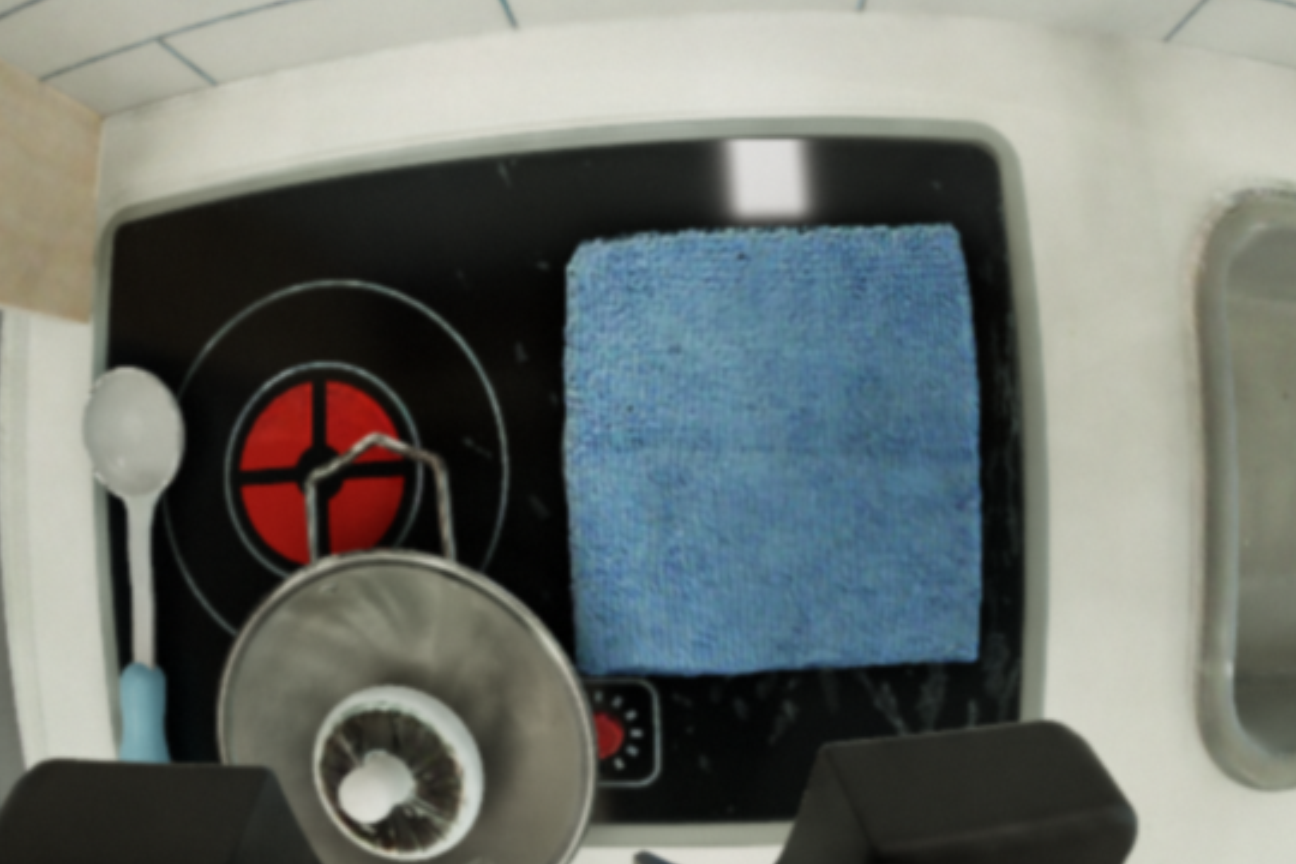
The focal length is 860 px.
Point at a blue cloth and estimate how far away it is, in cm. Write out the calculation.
Location: (721, 538)
Edge pixels: (764, 228), (781, 669)
Span in the image = √((781 − 764)² + (669 − 228)²) = 441 px
Physical span ≈ 10.9 cm
Distance = focal length × physical span ÷ span in the image = 860 × 10.9 ÷ 441 = 21.3 cm
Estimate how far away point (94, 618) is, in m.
0.245
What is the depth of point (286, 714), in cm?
21.9
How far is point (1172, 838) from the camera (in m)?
0.207
